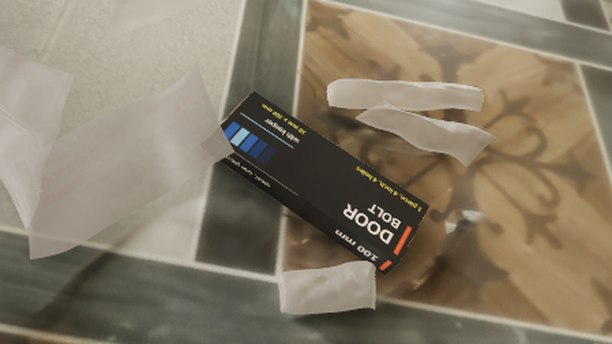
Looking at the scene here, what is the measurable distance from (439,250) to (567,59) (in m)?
0.250

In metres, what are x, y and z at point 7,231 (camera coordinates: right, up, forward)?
(-0.162, -0.032, 0.256)

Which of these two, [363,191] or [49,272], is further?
[363,191]

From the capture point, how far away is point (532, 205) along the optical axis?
1.205 ft

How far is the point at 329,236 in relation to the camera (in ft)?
1.014

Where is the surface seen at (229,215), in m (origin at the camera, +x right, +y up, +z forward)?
(-0.047, -0.026, 0.298)

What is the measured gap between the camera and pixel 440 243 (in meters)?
0.330

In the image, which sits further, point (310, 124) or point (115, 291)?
point (310, 124)

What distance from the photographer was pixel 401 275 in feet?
1.017

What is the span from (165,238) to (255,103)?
10.4 cm

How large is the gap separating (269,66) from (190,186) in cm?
11.9

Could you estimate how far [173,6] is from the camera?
0.374 m

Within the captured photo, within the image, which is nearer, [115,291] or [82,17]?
[115,291]

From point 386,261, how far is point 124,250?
0.149m

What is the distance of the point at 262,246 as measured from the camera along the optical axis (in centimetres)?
29.4

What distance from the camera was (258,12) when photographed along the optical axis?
0.395m

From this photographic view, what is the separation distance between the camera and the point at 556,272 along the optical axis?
0.343 m
